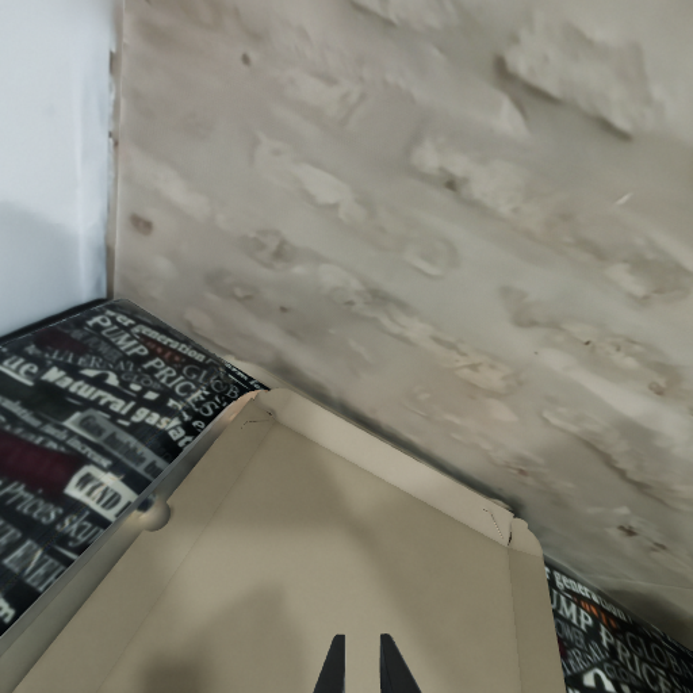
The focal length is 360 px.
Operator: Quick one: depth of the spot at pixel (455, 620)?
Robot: 14.4 inches.
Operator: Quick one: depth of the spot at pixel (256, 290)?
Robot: 19.2 inches.
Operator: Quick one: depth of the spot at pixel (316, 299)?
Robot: 18.2 inches.
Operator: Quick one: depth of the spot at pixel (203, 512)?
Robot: 13.6 inches.
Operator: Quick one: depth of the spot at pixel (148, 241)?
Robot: 20.3 inches.
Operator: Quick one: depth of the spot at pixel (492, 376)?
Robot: 16.8 inches.
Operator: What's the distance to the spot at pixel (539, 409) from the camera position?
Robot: 16.7 inches.
